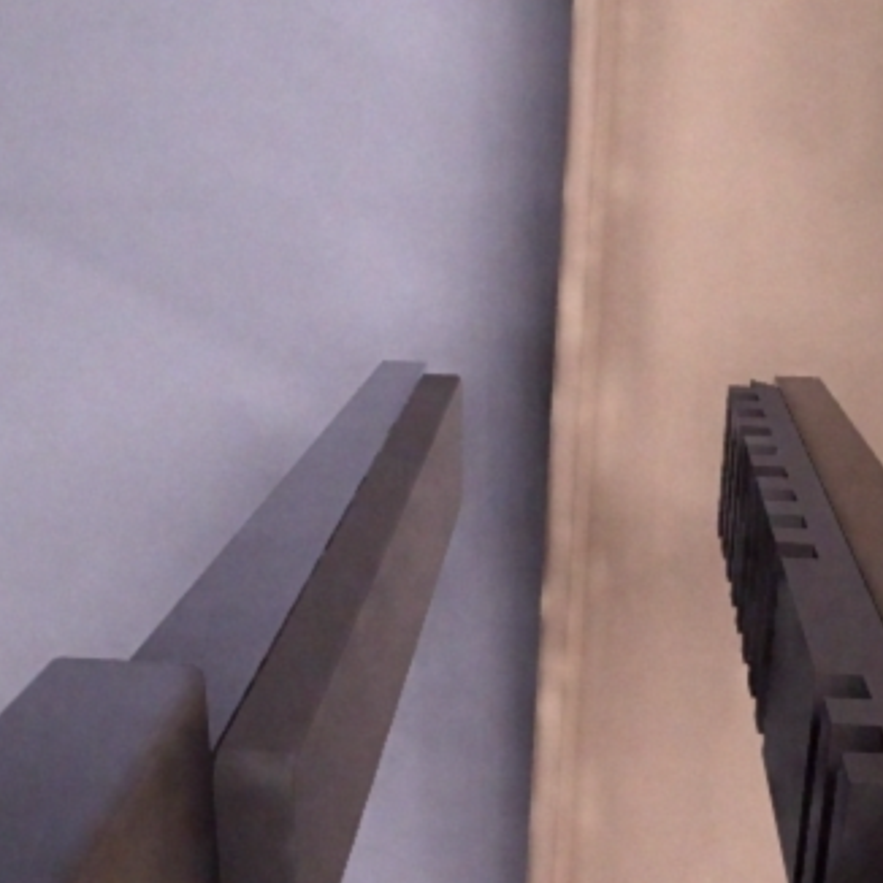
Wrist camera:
Along where the gripper points, the separation between its tips and the point at column 307, row 199 is 20mm.
The side of the gripper that the point at column 307, row 199 is on is the left.
According to the wrist camera, the point at column 307, row 199 sits relative to the claw's center line at 17mm up.
